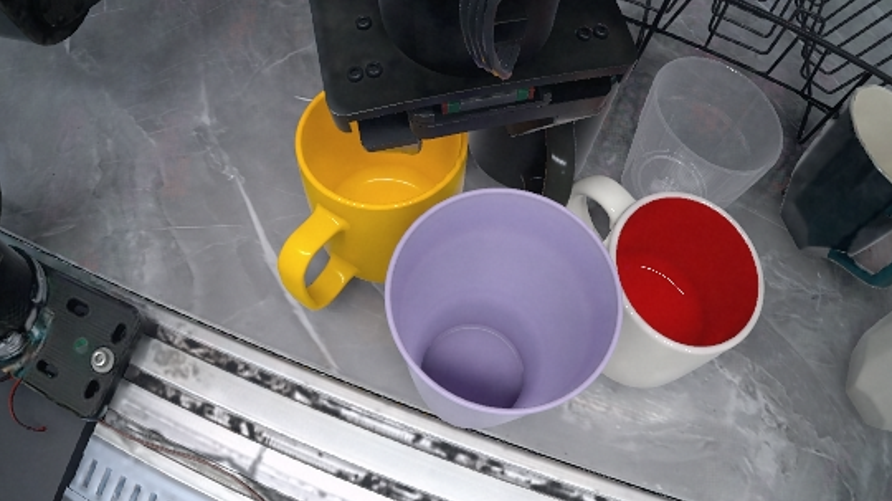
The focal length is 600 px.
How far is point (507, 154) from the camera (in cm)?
34.4
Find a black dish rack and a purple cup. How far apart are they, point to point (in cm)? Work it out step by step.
Black dish rack: pixel (816, 38), depth ≈ 28.4 cm
Purple cup: pixel (540, 329), depth ≈ 29.4 cm
Offset in the image plane ≈ 25.3 cm
Depth offset = 29.4 - 28.4 = 1.0 cm
Distance = √(offset in the image plane² + depth offset²) = √(25.3² + 1.0²) = 25.3 cm
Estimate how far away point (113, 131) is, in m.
0.396
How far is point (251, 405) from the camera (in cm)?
32.3
